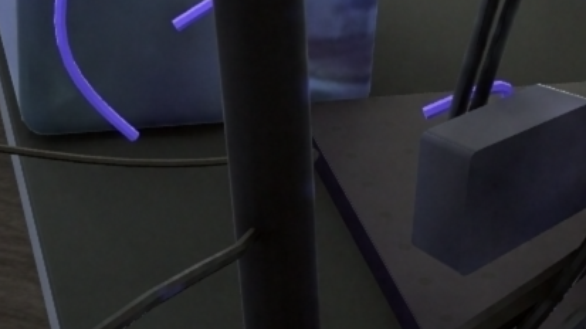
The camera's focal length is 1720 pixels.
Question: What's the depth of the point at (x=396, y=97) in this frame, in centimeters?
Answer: ~80.1 centimeters

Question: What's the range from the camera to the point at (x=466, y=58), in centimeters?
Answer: ~50.4 centimeters

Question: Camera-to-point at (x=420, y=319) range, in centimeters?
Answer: ~64.0 centimeters

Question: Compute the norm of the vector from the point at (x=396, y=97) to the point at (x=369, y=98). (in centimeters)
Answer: ~1.3 centimeters

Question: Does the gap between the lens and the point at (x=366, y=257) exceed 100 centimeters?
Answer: no

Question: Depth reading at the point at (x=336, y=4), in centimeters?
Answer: ~77.3 centimeters

